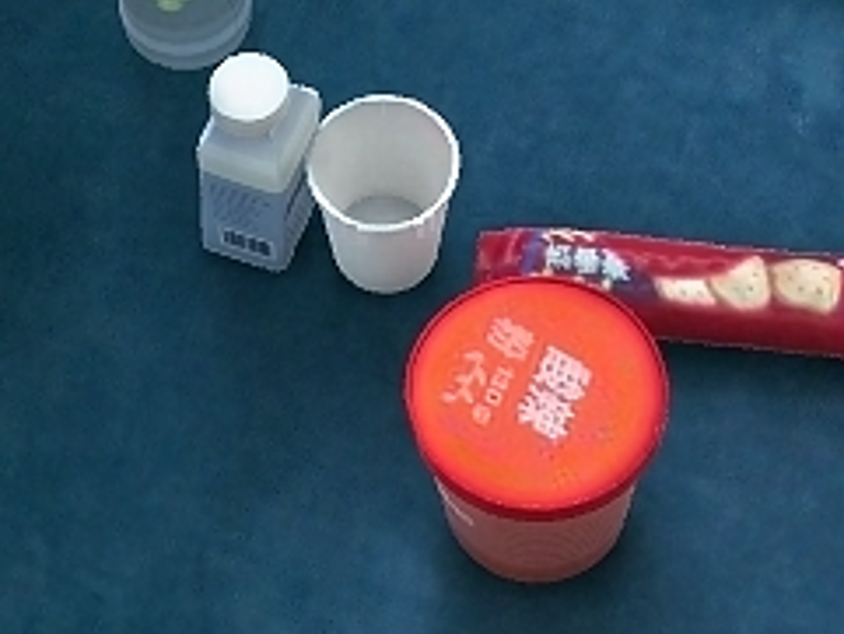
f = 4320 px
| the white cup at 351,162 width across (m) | 0.07 |
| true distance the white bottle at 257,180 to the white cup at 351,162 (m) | 0.08 |
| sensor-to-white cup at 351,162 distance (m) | 2.07 |
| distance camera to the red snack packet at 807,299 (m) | 2.06 |
